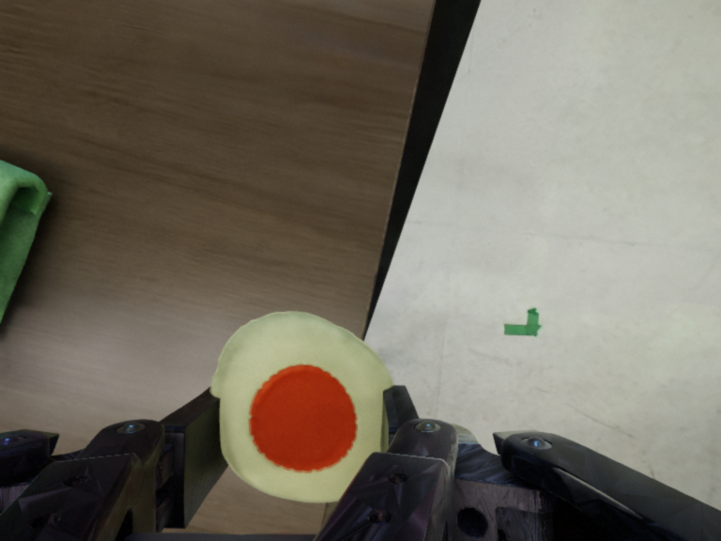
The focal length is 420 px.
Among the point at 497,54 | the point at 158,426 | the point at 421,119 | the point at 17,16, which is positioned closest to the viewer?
the point at 158,426

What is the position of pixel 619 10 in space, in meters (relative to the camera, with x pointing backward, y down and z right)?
(-0.888, -0.544, 0.542)

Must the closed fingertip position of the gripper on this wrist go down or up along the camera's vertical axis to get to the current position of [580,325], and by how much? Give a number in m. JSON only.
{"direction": "down", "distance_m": 0.073}

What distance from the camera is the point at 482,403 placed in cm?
90.8

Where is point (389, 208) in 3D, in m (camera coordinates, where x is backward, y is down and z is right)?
(-0.194, -0.028, 0.013)

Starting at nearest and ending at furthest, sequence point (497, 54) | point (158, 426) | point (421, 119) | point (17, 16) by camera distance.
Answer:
point (158, 426), point (17, 16), point (421, 119), point (497, 54)

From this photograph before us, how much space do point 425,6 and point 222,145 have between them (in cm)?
11.1

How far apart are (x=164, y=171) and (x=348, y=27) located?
0.347 feet

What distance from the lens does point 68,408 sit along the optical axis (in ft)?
0.641

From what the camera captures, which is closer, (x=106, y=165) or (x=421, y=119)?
(x=106, y=165)

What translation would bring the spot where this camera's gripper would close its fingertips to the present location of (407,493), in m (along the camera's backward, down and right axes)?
(0.078, -0.018, 0.021)

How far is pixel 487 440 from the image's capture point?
0.910 metres

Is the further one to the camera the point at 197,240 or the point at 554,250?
the point at 554,250

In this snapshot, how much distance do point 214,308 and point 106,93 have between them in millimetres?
108

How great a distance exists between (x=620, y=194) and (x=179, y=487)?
1020 millimetres

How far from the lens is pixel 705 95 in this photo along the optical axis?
2.925 feet

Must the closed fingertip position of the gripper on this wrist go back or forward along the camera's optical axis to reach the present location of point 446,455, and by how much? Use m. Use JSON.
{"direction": "back", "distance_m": 0.059}

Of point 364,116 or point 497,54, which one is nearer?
point 364,116

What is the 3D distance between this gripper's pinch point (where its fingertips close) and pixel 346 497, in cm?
8.2

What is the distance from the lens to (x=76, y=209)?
0.193 meters

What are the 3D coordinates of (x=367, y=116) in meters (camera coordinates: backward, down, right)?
(-0.192, -0.070, 0.003)

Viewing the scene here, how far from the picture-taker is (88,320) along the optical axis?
19.4 cm

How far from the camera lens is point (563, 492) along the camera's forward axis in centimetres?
6.4

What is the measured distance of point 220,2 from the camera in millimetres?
190

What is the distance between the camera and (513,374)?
907 mm

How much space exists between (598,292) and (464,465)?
95.6 centimetres

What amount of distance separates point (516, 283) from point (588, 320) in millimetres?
173
